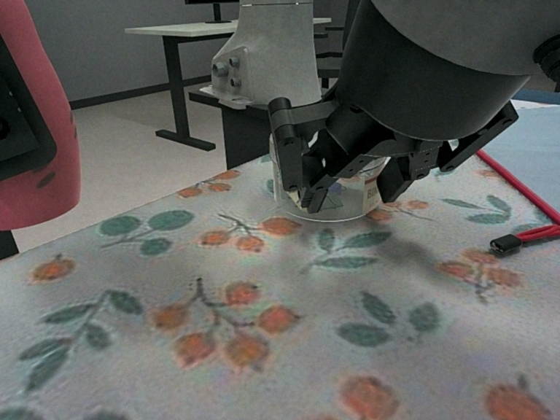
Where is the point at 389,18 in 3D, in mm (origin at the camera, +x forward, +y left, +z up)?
(134, -36, 62)

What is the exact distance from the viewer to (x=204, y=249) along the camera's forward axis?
28.8 cm

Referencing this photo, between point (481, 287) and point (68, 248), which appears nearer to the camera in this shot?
point (481, 287)

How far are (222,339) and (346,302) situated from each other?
0.072 metres

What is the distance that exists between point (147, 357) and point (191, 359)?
0.022 metres

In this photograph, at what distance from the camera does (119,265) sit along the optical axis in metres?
0.273

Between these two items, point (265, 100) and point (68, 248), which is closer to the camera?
point (68, 248)

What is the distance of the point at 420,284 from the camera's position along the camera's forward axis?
24.6 cm

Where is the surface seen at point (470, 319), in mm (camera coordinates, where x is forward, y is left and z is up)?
(219, -102, -58)

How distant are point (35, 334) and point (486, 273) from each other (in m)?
0.263

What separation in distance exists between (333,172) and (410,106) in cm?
7.7

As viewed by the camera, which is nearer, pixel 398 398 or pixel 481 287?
pixel 398 398

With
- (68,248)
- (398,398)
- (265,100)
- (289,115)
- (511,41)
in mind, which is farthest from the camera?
(265,100)

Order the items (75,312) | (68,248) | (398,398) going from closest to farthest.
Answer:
(398,398)
(75,312)
(68,248)

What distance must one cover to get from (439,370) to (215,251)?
0.158 m

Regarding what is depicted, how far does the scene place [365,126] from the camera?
0.201 m

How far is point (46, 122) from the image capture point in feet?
0.389

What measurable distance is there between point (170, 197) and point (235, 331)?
7.15 inches

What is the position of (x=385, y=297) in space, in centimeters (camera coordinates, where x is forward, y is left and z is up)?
(23.7, -6.1, -5.0)

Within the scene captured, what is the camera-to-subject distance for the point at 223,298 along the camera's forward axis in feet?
0.786

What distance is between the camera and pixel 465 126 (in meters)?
0.167

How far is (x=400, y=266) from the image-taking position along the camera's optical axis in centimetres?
26.3

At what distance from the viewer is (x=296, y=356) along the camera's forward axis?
0.200 meters
